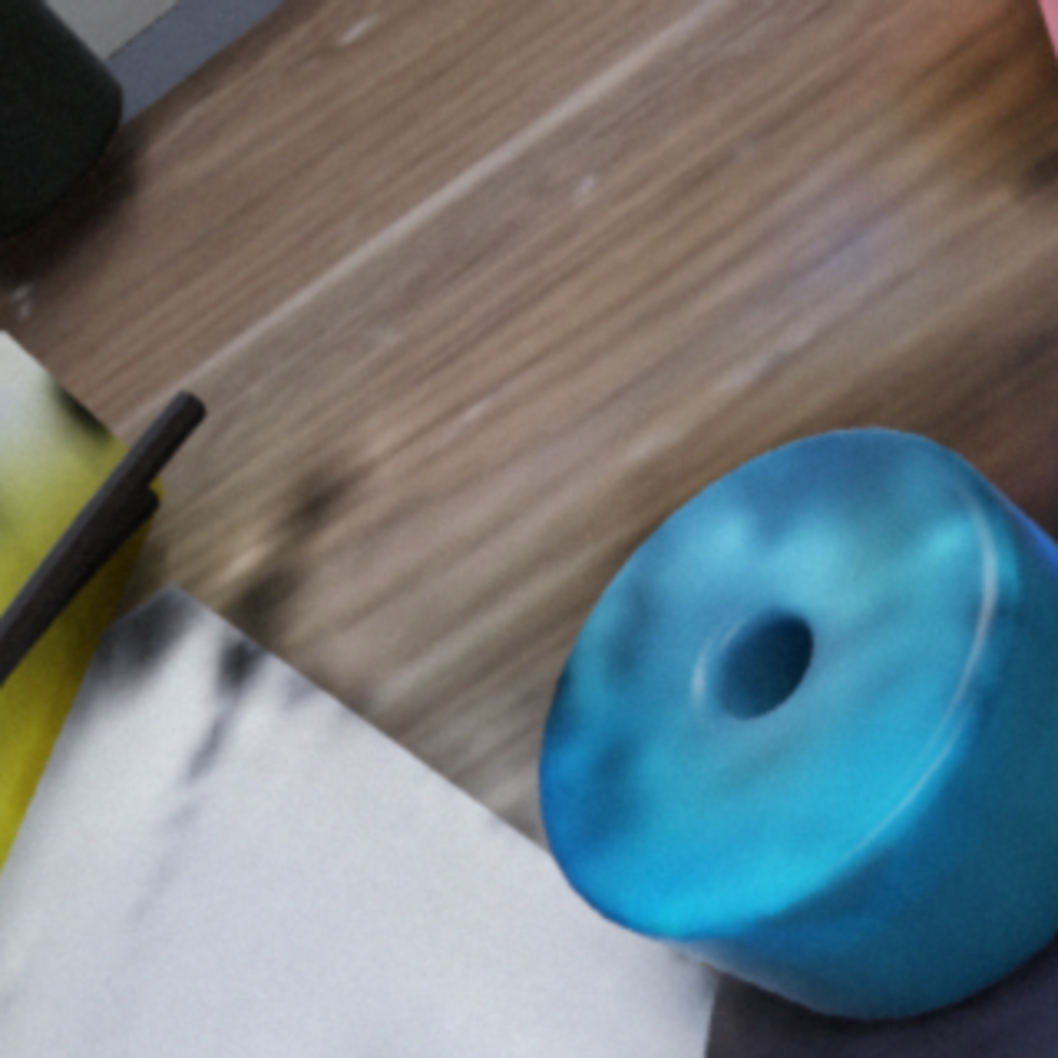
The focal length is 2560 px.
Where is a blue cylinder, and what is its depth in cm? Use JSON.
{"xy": [805, 834], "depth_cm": 23.1}
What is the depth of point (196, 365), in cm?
43.5
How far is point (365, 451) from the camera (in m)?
0.384
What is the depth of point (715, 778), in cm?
24.3
